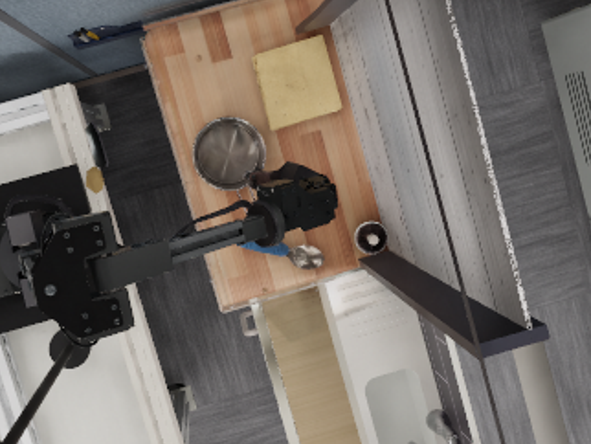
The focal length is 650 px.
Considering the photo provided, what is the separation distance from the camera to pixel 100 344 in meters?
0.954

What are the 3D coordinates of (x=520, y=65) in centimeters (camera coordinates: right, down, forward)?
(50.3, -35.5, 149.4)

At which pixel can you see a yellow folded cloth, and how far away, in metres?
[301, 77], 0.893 metres

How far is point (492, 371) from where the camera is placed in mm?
1569

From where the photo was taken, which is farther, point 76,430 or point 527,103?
point 527,103

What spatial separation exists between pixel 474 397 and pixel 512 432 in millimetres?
125

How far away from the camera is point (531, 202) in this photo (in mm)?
1535

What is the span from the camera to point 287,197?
651 mm

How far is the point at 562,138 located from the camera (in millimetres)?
1527

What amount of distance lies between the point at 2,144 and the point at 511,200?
43.57 inches

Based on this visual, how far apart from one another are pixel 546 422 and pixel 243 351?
945mm

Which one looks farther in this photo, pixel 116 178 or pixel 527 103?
pixel 527 103

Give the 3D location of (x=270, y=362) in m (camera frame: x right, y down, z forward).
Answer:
(-0.040, 0.217, 1.026)

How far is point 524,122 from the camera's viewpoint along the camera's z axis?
1.510 meters

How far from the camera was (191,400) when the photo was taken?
1.391 metres

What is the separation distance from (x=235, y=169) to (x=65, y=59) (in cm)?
36.9

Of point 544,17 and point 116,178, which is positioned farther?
point 544,17

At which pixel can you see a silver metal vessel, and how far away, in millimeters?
(234, 140), 898 millimeters

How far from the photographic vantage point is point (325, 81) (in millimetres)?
899
